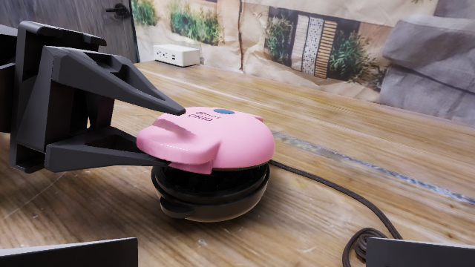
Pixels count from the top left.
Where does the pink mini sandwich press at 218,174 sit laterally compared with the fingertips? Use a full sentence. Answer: In the left-right direction, the pink mini sandwich press at 218,174 is displaced from the claw by 2.4 centimetres to the left.
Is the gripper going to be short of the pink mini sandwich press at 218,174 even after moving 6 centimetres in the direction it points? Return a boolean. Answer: True
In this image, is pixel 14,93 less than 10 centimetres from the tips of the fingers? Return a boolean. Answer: False
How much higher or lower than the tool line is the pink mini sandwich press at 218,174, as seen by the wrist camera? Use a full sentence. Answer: Aligning the fingers with the pink mini sandwich press at 218,174, as seen in the wrist camera, takes a vertical move of 0.7 centimetres up.
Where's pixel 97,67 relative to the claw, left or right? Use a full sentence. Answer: To center on pixel 97,67, the arm must translate left.
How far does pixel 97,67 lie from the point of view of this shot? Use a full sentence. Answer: The depth of pixel 97,67 is 16.6 centimetres.
